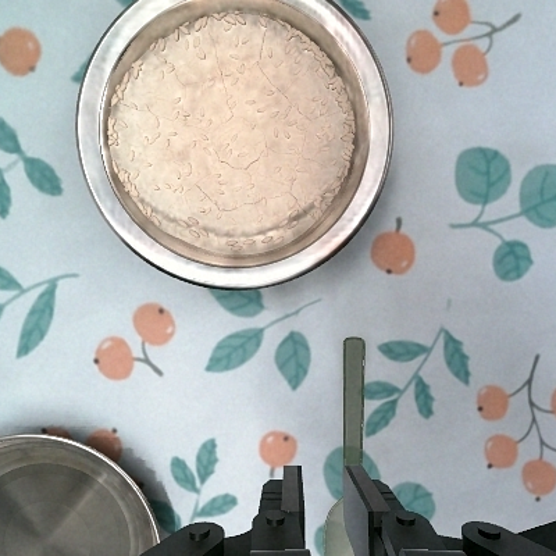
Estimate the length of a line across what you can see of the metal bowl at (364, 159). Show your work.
Physical span: about 13.5 cm
Edge pixels: (76, 145), (393, 145)
Apparent span = 393 - 76 = 317 px
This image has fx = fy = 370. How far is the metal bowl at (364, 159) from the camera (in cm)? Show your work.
Depth = focal length * physical span / apparent span = 370 * 13.5 / 317 = 15.8 cm
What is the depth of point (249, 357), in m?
0.201
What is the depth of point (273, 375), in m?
0.202
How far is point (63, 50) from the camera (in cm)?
19.1
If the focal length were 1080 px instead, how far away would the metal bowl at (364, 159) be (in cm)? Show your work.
Depth = focal length * physical span / apparent span = 1080 * 13.5 / 317 = 46.0 cm
